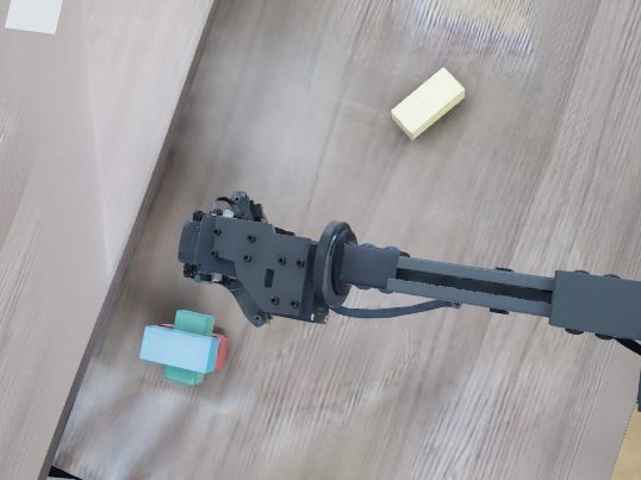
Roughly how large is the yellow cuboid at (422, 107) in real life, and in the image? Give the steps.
True span ≈ 6.3 cm
Edges: (400, 126), (456, 80)
Span in the image = √((456 − 400)² + (126 − 80)²) = 72 px
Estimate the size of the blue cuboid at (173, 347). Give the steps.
True span ≈ 6.4 cm
Edges: (143, 341), (216, 357)
Span in the image = √((216 − 143)² + (357 − 341)²) = 75 px
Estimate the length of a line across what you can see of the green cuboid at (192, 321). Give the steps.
True span ≈ 3.5 cm
Edges: (175, 318), (213, 326)
Span in the image = √((213 − 175)² + (326 − 318)²) = 39 px
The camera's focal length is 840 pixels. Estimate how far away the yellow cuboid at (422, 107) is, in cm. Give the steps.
Distance = focal length × true span ÷ span in the image = 840 × 6.3 ÷ 72 = 73.5 cm
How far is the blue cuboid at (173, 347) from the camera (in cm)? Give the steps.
Distance = focal length × true span ÷ span in the image = 840 × 6.4 ÷ 75 = 71.7 cm
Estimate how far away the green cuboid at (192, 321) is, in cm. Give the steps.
Distance = focal length × true span ÷ span in the image = 840 × 3.5 ÷ 39 = 75.4 cm
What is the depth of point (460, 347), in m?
0.74
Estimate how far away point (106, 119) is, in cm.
71.5
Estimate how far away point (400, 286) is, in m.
0.46
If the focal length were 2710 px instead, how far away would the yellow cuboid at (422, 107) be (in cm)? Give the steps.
Distance = focal length × true span ÷ span in the image = 2710 × 6.3 ÷ 72 = 237.1 cm
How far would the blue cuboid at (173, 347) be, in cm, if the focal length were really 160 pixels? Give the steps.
Distance = focal length × true span ÷ span in the image = 160 × 6.4 ÷ 75 = 13.7 cm
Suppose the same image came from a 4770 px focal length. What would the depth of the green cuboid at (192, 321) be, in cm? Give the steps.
Distance = focal length × true span ÷ span in the image = 4770 × 3.5 ÷ 39 = 428.1 cm
